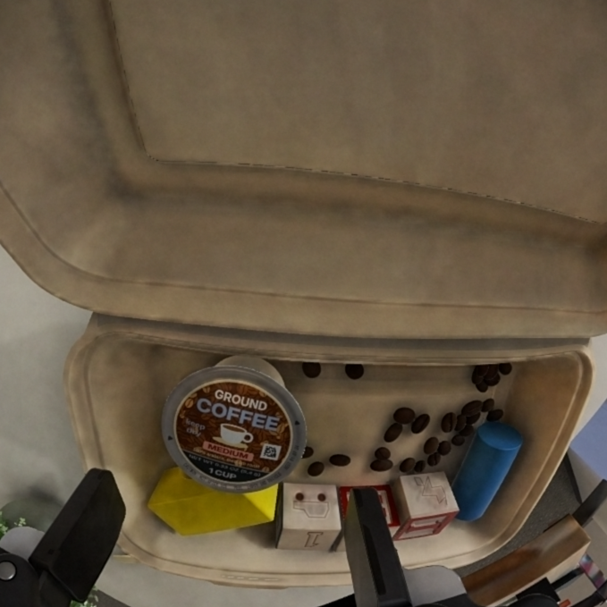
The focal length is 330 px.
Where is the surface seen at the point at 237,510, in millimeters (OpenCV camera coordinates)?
(-29, 98, 132)

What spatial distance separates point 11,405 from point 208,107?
0.763 ft

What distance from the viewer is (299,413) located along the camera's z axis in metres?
0.104

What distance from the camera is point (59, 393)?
15.3 centimetres

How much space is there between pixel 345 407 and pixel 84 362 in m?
0.116

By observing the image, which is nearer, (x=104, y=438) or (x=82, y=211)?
(x=82, y=211)

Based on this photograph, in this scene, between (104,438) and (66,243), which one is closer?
(66,243)

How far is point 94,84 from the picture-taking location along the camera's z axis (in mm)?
54

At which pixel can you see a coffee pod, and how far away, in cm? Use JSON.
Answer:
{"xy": [214, 408], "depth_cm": 10.1}

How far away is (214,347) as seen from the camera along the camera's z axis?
107mm

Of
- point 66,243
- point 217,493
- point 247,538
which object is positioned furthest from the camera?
point 247,538

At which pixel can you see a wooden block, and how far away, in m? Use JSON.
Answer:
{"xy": [300, 521], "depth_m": 0.142}

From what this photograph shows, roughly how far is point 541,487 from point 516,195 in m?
0.171

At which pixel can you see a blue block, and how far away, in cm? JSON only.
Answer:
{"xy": [485, 473], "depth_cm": 14.8}

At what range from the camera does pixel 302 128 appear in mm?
65

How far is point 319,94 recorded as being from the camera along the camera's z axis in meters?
0.057

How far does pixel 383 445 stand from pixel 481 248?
0.373ft

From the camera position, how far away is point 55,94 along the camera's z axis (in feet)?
0.159

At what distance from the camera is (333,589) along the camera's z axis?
22.0 centimetres

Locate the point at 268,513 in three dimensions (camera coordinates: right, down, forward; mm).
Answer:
(-15, 100, 134)
